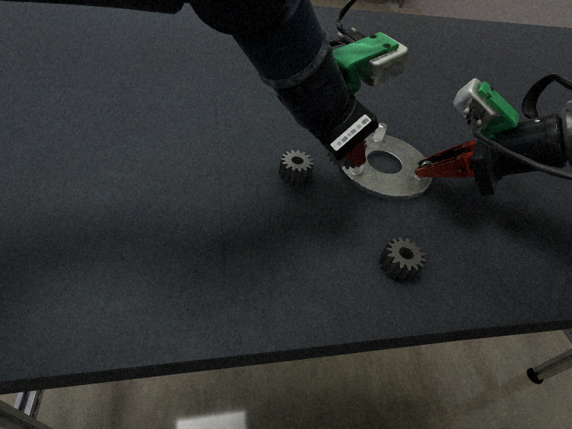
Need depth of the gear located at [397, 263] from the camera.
0.359 m.

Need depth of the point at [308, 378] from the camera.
1.151 m.

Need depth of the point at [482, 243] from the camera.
0.423 m.

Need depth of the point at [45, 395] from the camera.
1.025 m.

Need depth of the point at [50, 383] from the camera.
0.281 m.

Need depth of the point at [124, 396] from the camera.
1.049 m.

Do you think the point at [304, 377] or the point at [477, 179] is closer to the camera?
The point at [477, 179].

